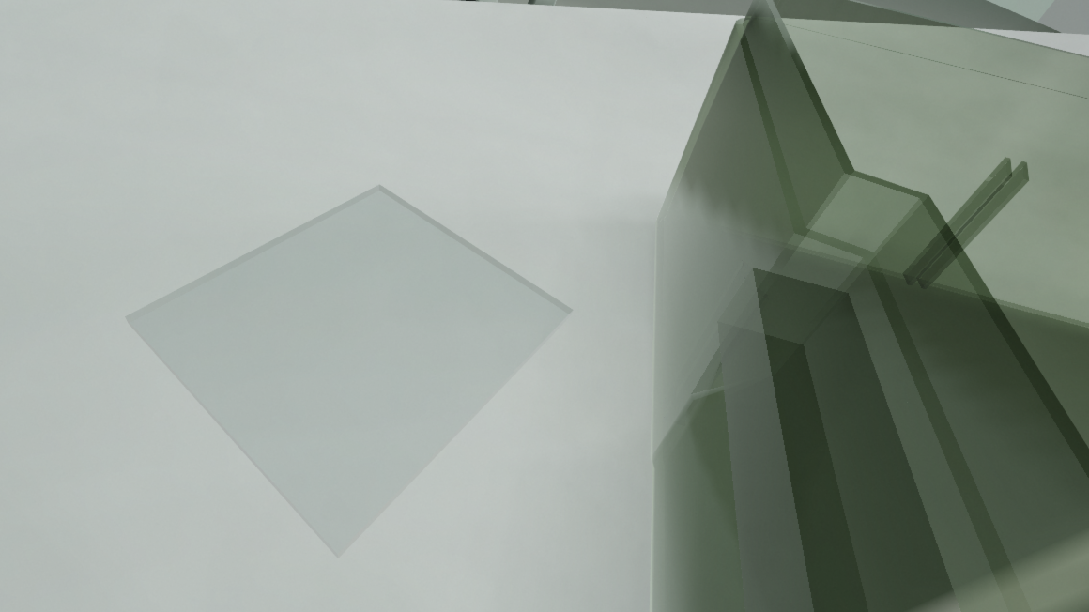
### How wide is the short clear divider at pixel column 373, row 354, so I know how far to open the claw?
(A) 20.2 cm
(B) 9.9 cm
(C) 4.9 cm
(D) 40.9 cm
C

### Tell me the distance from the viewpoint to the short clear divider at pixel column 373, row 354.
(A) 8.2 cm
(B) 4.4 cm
A

